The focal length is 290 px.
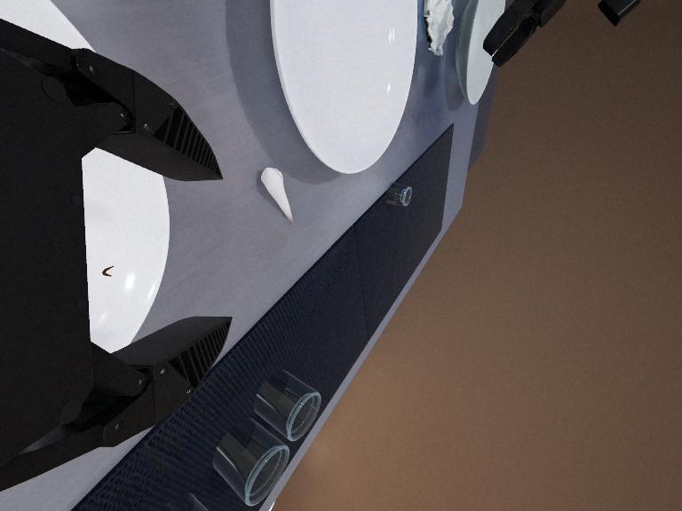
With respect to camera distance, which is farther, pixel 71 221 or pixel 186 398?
pixel 186 398

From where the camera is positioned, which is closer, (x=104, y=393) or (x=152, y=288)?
(x=104, y=393)

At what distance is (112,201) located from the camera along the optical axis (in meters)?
0.21

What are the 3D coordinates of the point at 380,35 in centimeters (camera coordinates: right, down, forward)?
(6.0, -33.5, 44.5)

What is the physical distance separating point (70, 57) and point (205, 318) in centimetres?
12.1

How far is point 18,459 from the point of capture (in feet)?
0.22

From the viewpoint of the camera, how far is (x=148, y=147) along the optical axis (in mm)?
118

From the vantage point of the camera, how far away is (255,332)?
427mm

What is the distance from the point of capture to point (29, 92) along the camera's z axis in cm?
5.9

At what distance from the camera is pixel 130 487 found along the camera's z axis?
330mm

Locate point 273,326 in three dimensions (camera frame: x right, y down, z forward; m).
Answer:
(-0.106, 0.111, 0.460)

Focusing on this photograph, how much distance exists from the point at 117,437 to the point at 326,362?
0.60m

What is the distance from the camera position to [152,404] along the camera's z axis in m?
0.10

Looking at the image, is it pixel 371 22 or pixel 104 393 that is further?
pixel 371 22

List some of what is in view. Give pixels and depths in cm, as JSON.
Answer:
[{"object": "tumbler", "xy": [259, 458], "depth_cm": 40.9}, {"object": "dark mat", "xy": [416, 224], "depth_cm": 90.4}, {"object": "crumpled white napkin", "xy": [434, 17], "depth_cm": 56.3}, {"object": "small glass", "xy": [394, 192], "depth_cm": 65.0}]

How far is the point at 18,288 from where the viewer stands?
2.22 inches

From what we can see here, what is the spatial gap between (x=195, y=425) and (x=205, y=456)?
7.2cm
